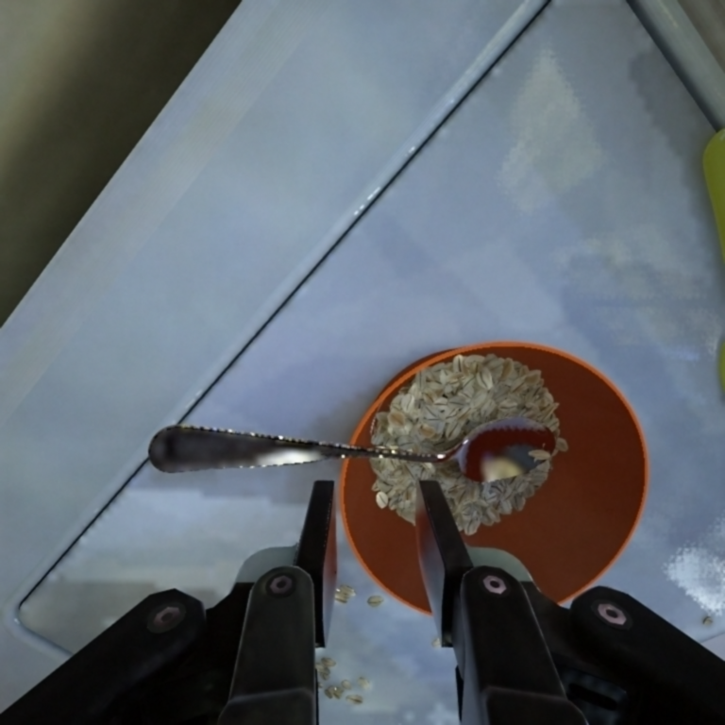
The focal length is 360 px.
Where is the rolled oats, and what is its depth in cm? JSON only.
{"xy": [412, 402], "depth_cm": 15.5}
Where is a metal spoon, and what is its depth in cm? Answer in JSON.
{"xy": [178, 450], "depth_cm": 10.4}
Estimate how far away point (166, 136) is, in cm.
15.0
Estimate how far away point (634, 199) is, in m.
0.164
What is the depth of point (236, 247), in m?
0.163
